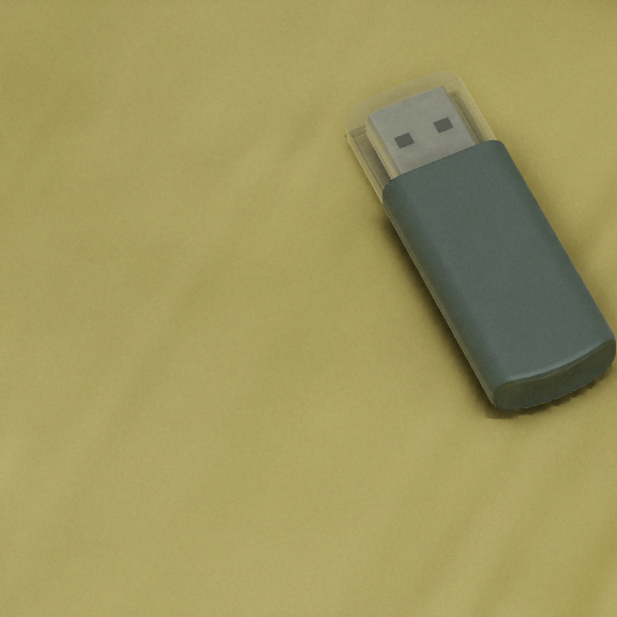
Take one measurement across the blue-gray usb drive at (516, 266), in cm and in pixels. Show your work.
Physical span ~ 1.9 cm
Opposite edges: (439, 309), (561, 242)
Apparent span = sqrt((561 - 439)**2 + (309 - 242)**2) = 139 px
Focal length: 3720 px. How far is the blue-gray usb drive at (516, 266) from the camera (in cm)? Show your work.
Depth = focal length * physical span / apparent span = 3720 * 1.9 / 139 = 50.8 cm
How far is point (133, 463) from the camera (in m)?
0.502
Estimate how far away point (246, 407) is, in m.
0.506
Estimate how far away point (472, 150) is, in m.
0.517
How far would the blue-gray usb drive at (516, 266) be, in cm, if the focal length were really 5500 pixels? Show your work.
Depth = focal length * physical span / apparent span = 5500 * 1.9 / 139 = 75.2 cm
